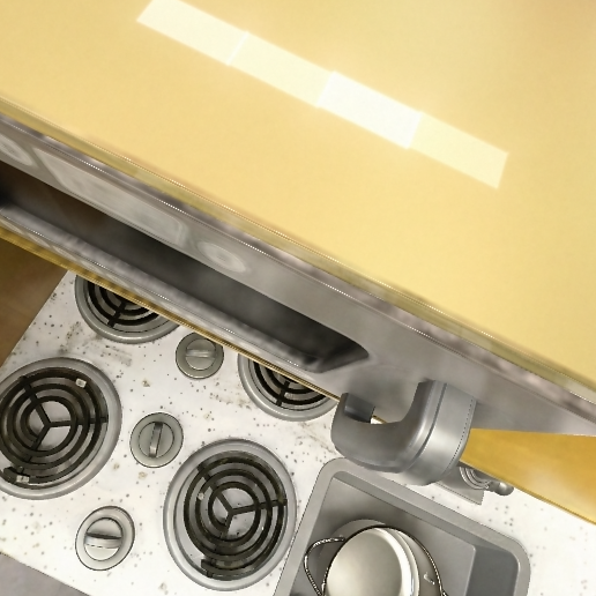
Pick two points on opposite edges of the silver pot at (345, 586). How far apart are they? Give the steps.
Real size ≈ 14.3 cm
Edges: (306, 572), (438, 572)
Size in pixels = 438 − 306 = 132 px
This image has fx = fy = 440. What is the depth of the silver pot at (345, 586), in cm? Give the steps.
Distance = focal length × real size ÷ size in pixels = 440 × 14.3 ÷ 132 = 47.7 cm
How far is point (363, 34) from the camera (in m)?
0.130
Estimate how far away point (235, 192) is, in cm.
10.6
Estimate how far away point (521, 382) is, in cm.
11.7
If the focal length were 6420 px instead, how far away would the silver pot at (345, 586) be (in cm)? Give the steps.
Distance = focal length × real size ÷ size in pixels = 6420 × 14.3 ÷ 132 = 695.5 cm
